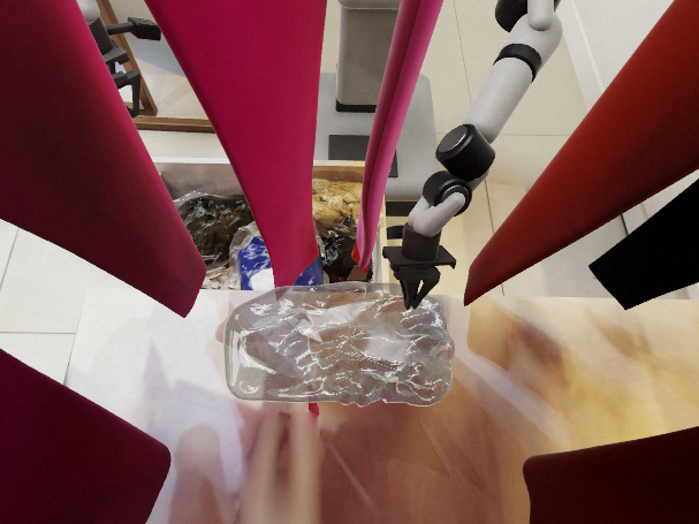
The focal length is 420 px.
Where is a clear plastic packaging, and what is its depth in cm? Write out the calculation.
Position in the image: (363, 356)
Opposite edges: (223, 343), (454, 343)
Apparent span = 454 - 223 = 231 px
True span ~ 37.2 cm
Depth = focal length * true span / apparent span = 420 * 37.2 / 231 = 67.6 cm
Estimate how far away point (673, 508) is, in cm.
34.8
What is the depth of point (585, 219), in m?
0.438
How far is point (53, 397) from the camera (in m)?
0.347
